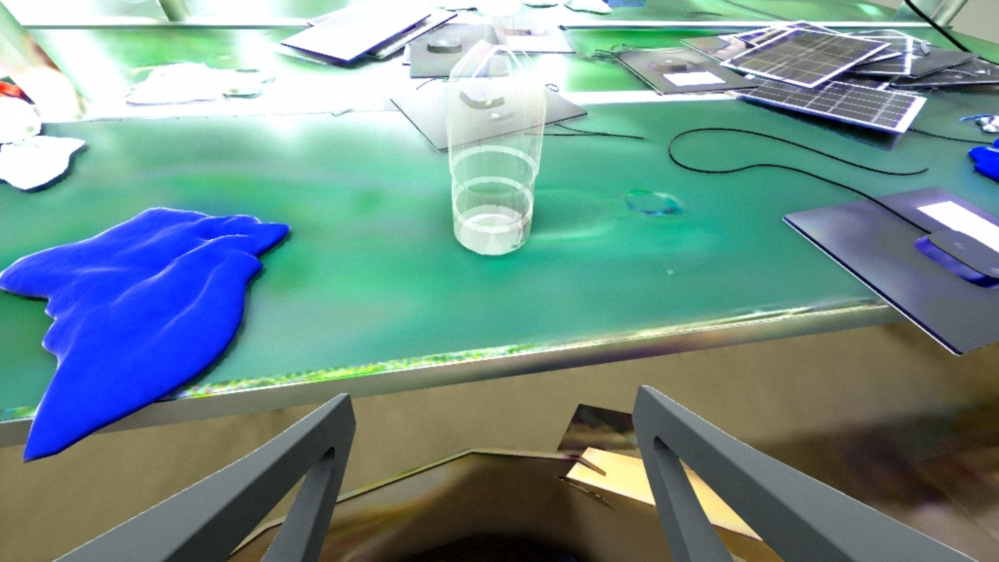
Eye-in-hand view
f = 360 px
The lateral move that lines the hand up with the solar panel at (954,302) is 15in right.
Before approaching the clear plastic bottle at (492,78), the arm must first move 0in left and 4in up.
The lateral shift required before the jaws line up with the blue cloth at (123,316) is 9in left.
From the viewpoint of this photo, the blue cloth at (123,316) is 9in away.
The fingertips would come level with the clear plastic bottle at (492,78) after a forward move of 6in.
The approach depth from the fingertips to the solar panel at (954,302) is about 7in.
